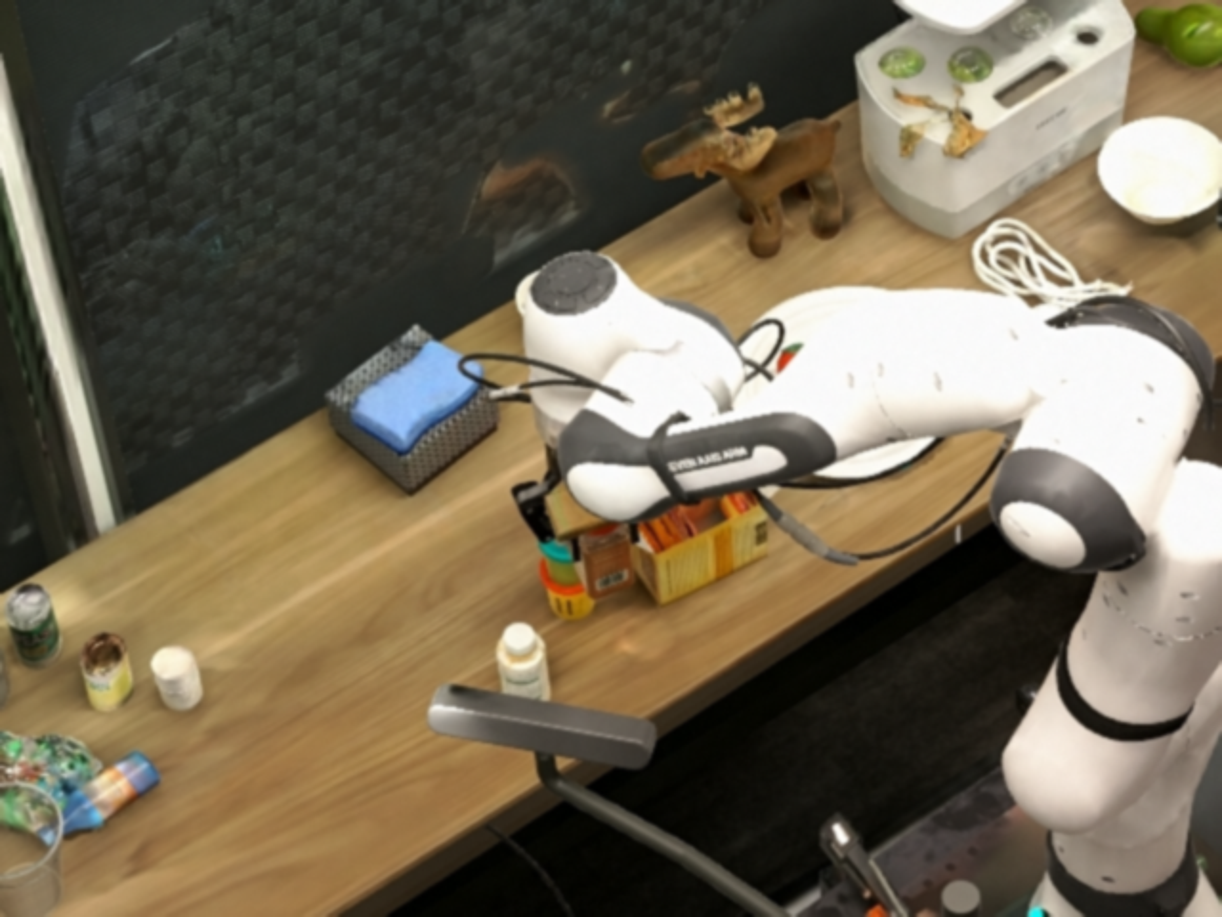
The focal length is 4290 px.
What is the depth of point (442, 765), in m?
3.703
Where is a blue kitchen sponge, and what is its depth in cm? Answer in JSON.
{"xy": [401, 417], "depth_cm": 382.5}
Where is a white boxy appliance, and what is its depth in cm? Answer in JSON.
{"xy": [1024, 54], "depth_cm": 396.2}
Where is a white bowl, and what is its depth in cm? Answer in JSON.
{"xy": [1175, 178], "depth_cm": 404.1}
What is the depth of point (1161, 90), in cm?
412.0
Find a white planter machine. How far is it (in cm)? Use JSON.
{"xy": [949, 209], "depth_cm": 397.9}
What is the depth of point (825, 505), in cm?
384.6
